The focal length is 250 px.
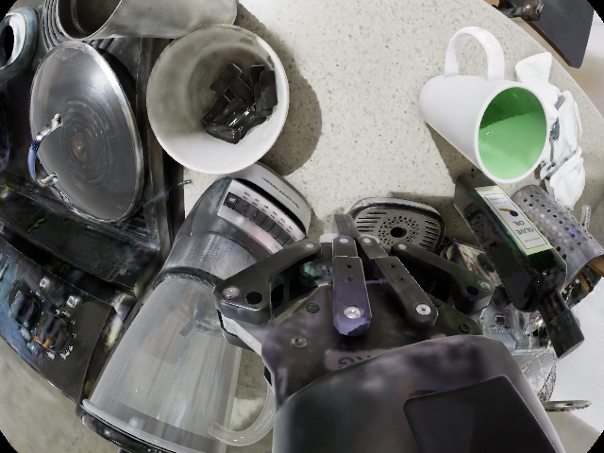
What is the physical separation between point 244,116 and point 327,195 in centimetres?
15.8

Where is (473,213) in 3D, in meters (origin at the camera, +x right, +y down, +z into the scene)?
(0.223, -0.017, 0.274)

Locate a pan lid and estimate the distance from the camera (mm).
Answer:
(99, 158), 244 mm

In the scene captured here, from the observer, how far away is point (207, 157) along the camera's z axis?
0.272 meters

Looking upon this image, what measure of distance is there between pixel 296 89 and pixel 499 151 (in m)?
0.237

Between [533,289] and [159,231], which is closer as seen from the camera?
[533,289]

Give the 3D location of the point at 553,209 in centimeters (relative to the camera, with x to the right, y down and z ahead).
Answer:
(36.5, -2.4, 23.3)

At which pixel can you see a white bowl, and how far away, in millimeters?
(195, 55), 217 millimeters

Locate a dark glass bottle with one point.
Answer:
[534,280]

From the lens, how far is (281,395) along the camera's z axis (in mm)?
55

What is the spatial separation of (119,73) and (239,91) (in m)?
0.168

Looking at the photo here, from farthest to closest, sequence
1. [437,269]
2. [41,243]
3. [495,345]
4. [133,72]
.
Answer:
1. [41,243]
2. [133,72]
3. [437,269]
4. [495,345]

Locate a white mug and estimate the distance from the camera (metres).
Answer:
(514,120), 0.166 metres

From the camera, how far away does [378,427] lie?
0.099ft

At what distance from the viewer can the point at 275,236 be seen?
30.2 cm

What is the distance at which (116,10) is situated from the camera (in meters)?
0.074

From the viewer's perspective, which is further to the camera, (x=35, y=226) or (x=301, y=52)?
(x=35, y=226)

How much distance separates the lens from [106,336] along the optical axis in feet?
0.751

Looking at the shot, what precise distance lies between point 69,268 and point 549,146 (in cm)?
77.0

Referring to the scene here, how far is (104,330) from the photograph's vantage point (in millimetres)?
225

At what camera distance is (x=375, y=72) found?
24.8 cm
